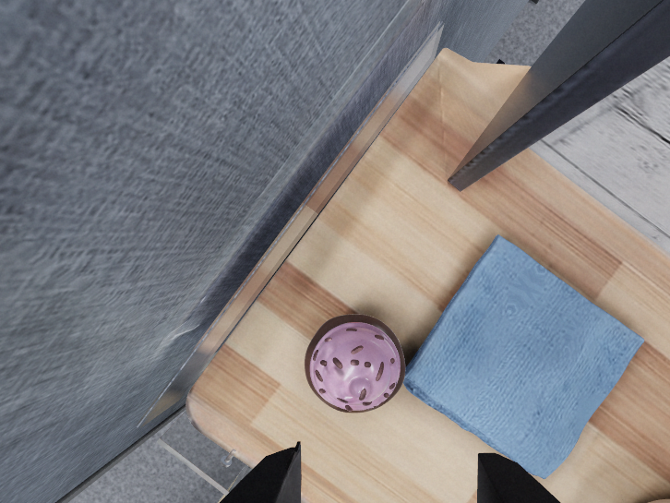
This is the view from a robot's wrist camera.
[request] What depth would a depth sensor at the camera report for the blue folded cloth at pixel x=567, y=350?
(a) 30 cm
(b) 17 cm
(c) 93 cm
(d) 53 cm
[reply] b
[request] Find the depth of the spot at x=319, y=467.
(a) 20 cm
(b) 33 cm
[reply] a
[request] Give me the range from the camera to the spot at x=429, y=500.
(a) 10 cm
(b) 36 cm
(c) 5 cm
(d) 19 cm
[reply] d
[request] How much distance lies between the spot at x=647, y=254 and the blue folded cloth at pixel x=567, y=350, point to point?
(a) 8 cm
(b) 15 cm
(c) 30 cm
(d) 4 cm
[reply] a
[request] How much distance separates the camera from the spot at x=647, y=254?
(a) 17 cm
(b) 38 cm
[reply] a
